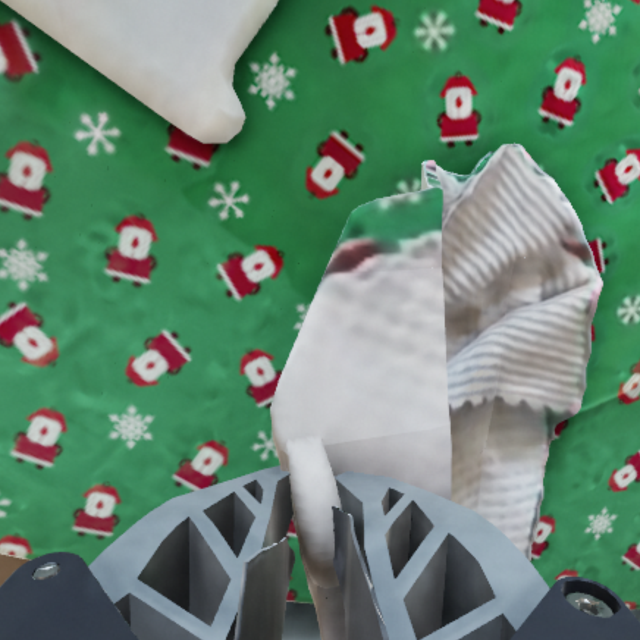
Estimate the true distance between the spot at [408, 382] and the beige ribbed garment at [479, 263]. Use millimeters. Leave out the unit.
66
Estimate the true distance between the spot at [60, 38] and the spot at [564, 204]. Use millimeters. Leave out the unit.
165
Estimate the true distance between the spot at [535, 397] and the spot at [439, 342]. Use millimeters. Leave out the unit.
93
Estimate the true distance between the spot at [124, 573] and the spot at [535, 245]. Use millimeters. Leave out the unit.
157
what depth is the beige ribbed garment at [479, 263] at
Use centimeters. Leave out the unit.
16
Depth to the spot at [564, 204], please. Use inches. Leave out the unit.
7
